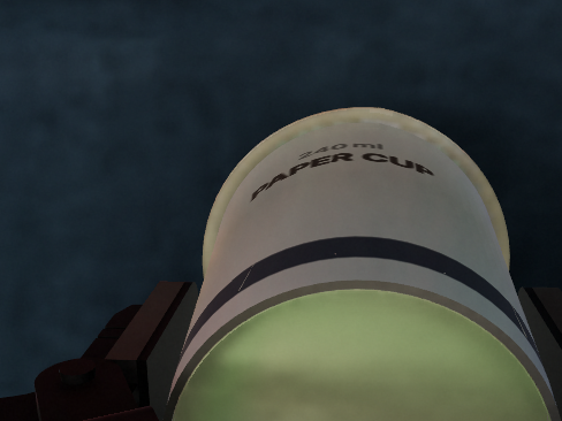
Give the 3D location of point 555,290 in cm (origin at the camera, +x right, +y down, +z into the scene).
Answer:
(5.1, 1.5, 13.9)

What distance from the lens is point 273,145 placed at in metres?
0.174

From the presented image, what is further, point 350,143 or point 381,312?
point 350,143

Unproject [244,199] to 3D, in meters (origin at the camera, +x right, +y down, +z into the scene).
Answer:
(-0.007, -0.002, 0.155)

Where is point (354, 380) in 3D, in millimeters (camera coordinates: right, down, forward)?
(10, 24, 105)

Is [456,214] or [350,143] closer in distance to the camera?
[456,214]

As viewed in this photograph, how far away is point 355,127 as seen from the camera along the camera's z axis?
6.58 inches

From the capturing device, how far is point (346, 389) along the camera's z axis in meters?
0.106

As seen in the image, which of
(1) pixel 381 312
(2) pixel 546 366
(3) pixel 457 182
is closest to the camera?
(1) pixel 381 312

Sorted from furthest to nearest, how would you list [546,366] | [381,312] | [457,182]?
1. [457,182]
2. [546,366]
3. [381,312]

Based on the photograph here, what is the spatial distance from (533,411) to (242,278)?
4.5 centimetres

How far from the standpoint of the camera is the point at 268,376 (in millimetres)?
106

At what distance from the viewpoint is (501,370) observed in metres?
0.103

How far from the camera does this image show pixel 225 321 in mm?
100

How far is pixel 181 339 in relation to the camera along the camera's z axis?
0.451 ft

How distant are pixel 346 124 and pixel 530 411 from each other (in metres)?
0.084

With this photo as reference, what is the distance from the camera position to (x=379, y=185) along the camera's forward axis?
0.428 ft

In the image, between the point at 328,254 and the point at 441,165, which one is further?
the point at 441,165

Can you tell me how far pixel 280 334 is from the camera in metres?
0.104

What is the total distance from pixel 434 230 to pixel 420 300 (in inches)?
0.74

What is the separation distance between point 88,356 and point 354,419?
47 millimetres

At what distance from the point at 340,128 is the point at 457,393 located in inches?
3.08
